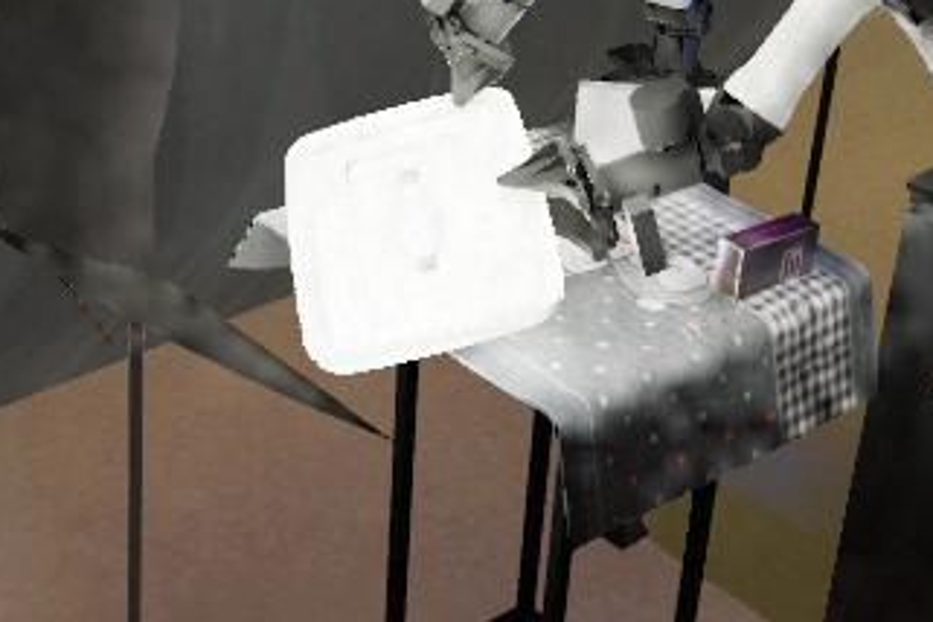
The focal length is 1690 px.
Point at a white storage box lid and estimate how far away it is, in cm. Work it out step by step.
Pixel: (431, 219)
Opposite edges: (291, 261), (546, 197)
Size in the image = sqrt((546 - 291)^2 + (261 - 197)^2) = 263 px
True size ≈ 28.6 cm
Depth = focal length * true size / size in the image = 1690 * 28.6 / 263 = 183.8 cm
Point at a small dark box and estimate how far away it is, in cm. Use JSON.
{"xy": [742, 251], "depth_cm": 178.0}
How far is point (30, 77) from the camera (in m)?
1.459
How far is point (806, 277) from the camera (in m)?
1.855
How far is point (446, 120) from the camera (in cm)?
195.7
